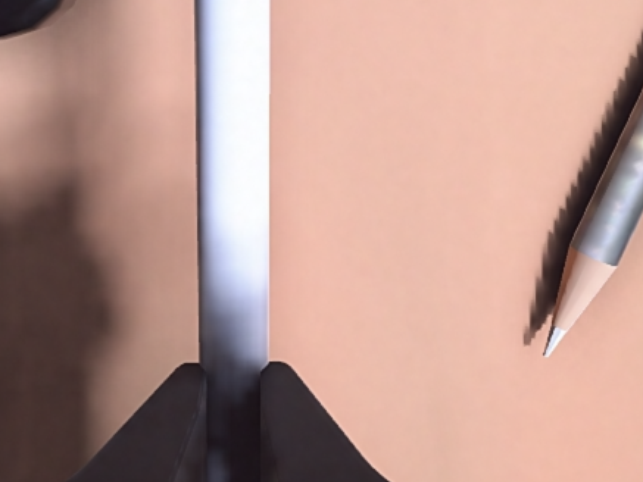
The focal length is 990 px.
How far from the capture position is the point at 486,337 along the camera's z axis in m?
0.16

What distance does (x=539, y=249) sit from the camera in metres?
0.15

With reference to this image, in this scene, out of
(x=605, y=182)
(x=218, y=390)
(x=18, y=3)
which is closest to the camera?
(x=218, y=390)

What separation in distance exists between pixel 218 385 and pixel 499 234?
65mm

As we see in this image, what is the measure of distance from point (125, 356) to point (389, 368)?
0.04 meters

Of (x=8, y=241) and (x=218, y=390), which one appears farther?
(x=8, y=241)

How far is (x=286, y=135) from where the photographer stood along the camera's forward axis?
0.481 ft

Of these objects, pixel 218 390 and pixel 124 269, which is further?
pixel 124 269

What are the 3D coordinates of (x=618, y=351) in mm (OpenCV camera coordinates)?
(46, 17, 160)

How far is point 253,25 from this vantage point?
9.3 cm

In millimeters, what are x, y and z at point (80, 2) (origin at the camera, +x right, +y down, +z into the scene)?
(-35, -34, 139)

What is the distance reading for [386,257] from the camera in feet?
0.50

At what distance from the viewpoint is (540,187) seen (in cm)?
15.2

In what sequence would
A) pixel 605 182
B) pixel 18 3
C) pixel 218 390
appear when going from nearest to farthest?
pixel 218 390, pixel 18 3, pixel 605 182

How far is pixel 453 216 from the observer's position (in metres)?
0.15

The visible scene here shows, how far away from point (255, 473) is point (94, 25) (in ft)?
0.23

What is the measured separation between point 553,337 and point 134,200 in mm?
66

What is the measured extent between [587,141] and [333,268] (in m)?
0.04

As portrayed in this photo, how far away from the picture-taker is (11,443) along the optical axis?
156 millimetres

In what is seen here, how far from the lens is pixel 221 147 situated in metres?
0.10

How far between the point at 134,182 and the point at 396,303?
0.04 m

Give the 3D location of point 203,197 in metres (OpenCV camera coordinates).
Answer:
(-0.012, -0.004, 0.099)

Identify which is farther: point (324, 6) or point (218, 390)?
point (324, 6)
